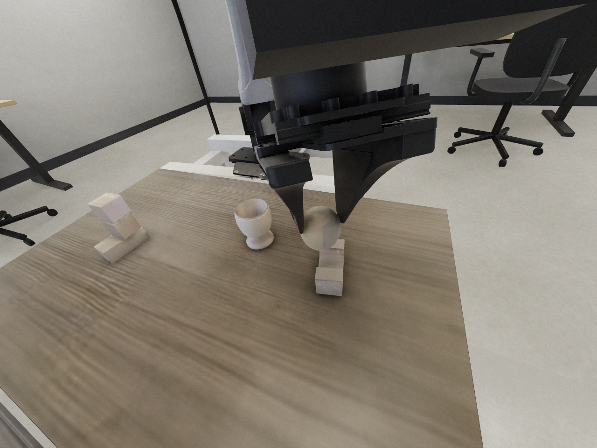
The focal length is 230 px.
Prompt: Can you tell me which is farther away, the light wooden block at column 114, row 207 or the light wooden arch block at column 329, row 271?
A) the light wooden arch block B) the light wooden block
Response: B

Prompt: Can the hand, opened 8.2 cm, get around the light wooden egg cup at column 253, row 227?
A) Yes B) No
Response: A

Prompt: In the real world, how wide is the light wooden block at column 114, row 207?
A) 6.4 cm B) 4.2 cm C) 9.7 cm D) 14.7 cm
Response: B

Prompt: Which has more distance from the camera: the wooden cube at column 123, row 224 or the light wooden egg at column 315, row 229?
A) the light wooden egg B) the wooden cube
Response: B

